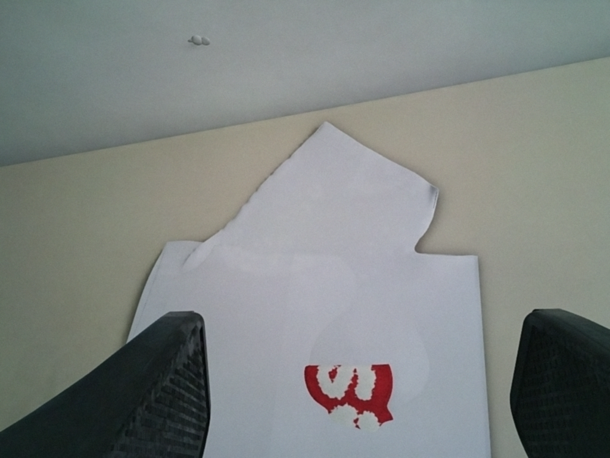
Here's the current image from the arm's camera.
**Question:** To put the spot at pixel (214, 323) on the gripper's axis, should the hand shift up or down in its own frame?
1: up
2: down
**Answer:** 2: down

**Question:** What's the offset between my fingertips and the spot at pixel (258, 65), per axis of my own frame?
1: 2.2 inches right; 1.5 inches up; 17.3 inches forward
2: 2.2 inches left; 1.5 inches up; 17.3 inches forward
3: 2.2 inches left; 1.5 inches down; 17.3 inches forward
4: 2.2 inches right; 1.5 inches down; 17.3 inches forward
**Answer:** 2: 2.2 inches left; 1.5 inches up; 17.3 inches forward

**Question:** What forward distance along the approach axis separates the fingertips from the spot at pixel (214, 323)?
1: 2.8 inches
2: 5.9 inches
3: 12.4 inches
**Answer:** 3: 12.4 inches

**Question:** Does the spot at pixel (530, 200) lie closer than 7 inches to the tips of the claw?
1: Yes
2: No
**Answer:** 2: No

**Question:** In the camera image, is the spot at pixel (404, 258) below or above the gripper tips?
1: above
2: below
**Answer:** 1: above

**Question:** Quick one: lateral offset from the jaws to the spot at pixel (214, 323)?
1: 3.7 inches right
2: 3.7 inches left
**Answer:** 2: 3.7 inches left

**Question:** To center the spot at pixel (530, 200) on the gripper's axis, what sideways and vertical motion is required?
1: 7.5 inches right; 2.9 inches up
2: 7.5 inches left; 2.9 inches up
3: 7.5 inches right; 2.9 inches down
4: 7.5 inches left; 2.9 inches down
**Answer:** 3: 7.5 inches right; 2.9 inches down

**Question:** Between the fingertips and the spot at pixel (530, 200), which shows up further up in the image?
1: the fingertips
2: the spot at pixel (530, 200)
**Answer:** 2: the spot at pixel (530, 200)

